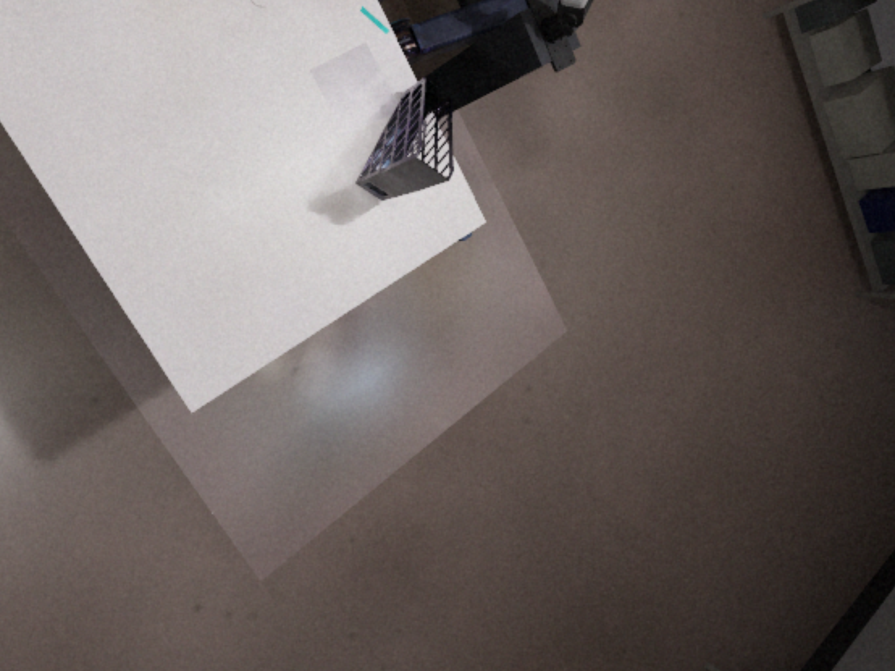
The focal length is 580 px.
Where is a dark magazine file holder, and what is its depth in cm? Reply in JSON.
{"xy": [393, 168], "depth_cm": 105.8}
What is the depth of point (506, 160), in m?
2.294
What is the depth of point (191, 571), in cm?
183.5
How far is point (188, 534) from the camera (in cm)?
183.1
